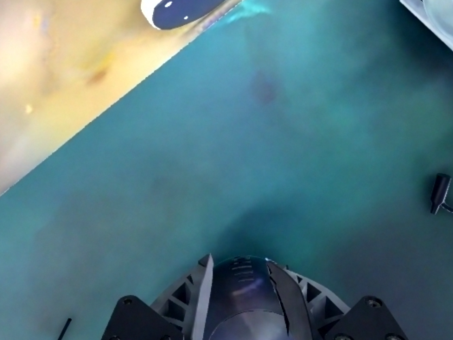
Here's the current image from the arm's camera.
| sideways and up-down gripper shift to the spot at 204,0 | left by 22 mm and up by 145 mm |
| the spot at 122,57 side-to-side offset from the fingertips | left by 90 mm |
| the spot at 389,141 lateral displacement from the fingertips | right by 136 mm |
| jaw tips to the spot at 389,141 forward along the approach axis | 145 mm |
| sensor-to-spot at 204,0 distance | 265 mm |
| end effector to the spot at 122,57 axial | 129 mm |
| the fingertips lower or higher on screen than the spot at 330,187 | lower |
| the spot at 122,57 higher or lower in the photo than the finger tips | higher |
